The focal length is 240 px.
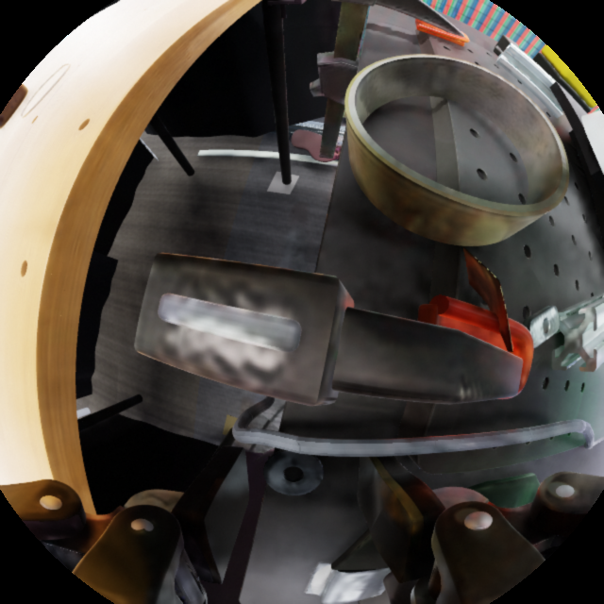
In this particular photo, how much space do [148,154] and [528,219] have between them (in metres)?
1.432

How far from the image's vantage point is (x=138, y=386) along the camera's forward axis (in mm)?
888

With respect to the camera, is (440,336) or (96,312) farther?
(96,312)

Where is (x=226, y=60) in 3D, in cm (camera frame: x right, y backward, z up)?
(-21.6, -43.0, 68.6)

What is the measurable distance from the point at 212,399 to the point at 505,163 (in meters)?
1.041

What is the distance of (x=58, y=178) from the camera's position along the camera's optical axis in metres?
0.065

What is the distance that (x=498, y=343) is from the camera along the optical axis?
61 millimetres

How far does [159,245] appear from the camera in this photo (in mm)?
939

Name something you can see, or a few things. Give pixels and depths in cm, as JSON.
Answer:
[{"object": "washer", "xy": [308, 478], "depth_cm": 7.2}]

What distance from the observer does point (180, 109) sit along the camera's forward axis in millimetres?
629

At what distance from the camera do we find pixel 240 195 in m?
0.958

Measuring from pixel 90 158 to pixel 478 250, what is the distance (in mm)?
165

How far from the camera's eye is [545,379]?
0.216ft

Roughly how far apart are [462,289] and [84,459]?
1003 mm

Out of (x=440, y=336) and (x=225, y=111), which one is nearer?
(x=440, y=336)

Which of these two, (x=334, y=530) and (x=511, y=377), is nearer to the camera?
(x=511, y=377)

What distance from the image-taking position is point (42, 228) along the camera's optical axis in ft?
0.206

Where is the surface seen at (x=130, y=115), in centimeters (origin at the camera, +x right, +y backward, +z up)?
(-9.0, -8.0, 9.8)
